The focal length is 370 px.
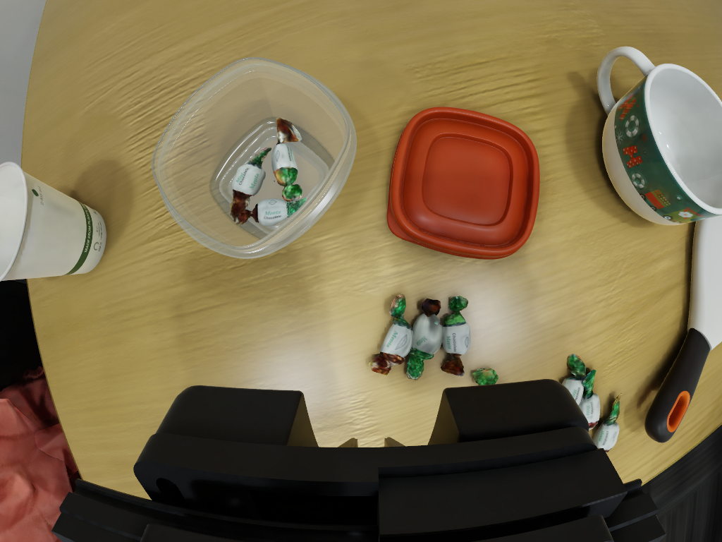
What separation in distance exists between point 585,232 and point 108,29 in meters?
0.543

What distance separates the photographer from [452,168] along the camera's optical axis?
10.31 inches

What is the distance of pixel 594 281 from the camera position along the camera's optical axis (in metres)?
0.257

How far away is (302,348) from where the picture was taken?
0.263 metres

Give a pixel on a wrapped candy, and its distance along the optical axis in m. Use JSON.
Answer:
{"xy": [577, 387], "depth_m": 0.238}

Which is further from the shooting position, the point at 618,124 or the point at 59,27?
the point at 59,27

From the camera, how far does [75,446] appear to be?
10.39 inches

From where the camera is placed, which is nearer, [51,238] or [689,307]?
[51,238]

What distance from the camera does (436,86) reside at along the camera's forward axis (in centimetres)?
27.3

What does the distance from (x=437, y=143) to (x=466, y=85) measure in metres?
0.067

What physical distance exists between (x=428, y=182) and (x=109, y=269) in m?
0.278

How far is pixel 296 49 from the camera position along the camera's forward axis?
28.1 cm

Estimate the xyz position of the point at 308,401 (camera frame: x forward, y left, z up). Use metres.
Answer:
(0.260, 0.039, -0.097)

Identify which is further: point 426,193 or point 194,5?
point 194,5

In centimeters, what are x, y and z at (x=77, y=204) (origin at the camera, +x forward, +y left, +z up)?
(24.2, 23.6, 5.6)

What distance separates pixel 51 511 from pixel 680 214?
769mm

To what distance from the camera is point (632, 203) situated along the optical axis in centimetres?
23.1

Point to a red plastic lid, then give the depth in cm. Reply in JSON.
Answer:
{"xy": [434, 185], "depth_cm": 26.1}

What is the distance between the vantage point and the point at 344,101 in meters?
0.275
